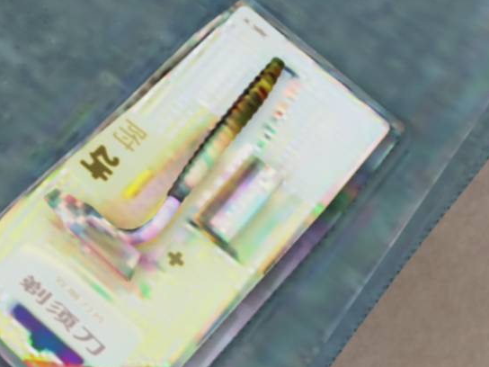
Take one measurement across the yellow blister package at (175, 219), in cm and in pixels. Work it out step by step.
True size ≈ 10.8 cm
Endpoints: (82, 138), (267, 300)
Size in the image = √((267 - 82)² + (300 - 138)²) = 246 px
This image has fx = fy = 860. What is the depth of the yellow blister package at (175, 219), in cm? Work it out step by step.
Distance = focal length · true size / size in the image = 860 · 10.8 / 246 = 37.8 cm
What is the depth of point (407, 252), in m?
0.40
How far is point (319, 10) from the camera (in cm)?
41.9
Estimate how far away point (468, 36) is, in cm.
42.8
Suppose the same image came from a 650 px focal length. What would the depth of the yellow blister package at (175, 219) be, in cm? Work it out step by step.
Distance = focal length · true size / size in the image = 650 · 10.8 / 246 = 28.5 cm
